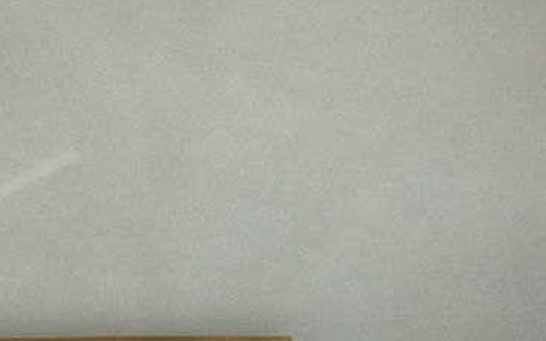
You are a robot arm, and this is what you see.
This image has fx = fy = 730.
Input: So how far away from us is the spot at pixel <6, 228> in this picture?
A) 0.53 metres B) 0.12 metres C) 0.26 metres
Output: B
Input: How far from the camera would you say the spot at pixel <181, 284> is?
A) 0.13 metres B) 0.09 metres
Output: A
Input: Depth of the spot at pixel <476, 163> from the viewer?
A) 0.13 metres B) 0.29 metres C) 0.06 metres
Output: A
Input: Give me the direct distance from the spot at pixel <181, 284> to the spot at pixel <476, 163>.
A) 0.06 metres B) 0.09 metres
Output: A
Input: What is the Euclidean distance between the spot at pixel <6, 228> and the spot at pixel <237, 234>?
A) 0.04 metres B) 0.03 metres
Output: A
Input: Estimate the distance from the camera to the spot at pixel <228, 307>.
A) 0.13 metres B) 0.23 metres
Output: A
